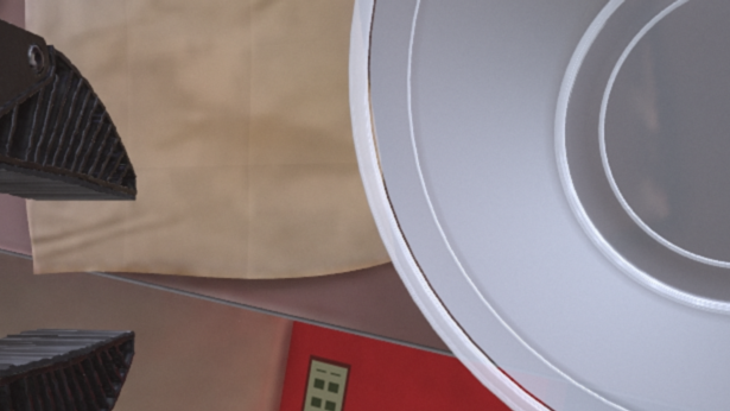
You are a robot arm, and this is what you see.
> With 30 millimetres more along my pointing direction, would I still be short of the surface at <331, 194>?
yep
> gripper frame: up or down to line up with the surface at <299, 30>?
up
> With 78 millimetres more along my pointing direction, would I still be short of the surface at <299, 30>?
nope
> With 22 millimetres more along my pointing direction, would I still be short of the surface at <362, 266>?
yep
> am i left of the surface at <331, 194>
yep
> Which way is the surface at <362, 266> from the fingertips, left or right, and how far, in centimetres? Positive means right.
6.2
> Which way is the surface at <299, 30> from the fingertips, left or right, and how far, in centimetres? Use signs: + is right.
4.2
